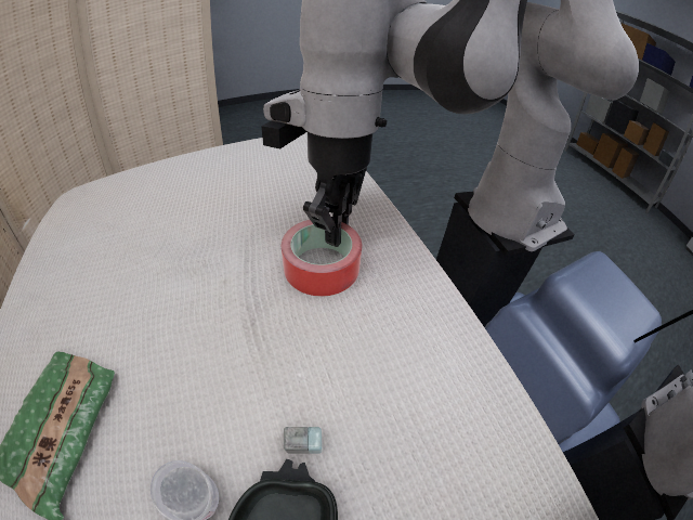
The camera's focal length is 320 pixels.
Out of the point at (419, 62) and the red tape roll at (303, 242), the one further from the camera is the red tape roll at (303, 242).
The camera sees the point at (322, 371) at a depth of 33.4 centimeters.
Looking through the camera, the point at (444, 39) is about 19.6 centimeters away.
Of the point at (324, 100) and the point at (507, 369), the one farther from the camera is the point at (507, 369).
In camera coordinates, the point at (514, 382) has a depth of 32.5 centimeters.
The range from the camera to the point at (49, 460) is 18.3 centimeters.
